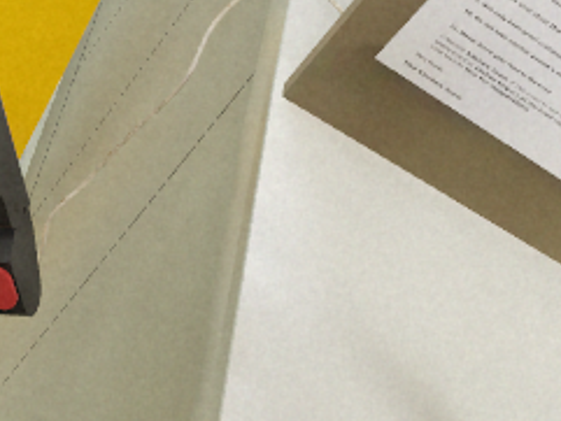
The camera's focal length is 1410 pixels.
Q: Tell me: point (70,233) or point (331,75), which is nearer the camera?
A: Point (331,75).
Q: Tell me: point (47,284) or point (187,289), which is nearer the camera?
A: Point (187,289).
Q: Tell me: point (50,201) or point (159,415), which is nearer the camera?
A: Point (159,415).
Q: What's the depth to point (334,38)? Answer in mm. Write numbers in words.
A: One thousand seventy millimetres.
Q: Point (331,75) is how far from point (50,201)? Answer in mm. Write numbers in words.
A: Nine hundred three millimetres.
